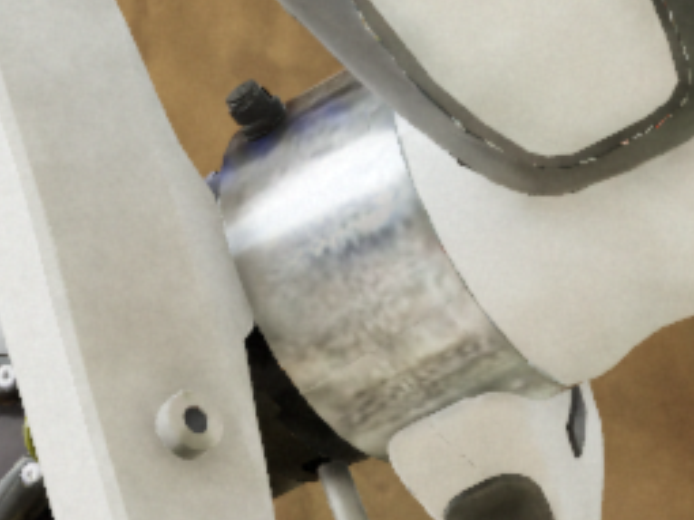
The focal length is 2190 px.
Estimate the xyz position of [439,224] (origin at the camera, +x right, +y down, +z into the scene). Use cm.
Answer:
(1.9, -0.7, 45.2)

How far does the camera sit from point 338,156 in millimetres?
466

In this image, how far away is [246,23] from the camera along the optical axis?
170.0 cm

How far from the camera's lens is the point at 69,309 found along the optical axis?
42.3 cm

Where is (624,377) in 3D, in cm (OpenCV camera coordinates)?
(20.9, 8.8, 163.8)

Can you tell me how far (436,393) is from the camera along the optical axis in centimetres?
47.2

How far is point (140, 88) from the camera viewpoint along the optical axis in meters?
0.465

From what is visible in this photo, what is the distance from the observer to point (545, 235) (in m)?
0.448

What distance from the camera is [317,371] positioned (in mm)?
471

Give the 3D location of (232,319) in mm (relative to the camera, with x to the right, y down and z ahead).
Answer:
(-23, 12, 458)

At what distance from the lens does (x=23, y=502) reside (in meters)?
0.524

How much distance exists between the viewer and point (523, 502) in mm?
493
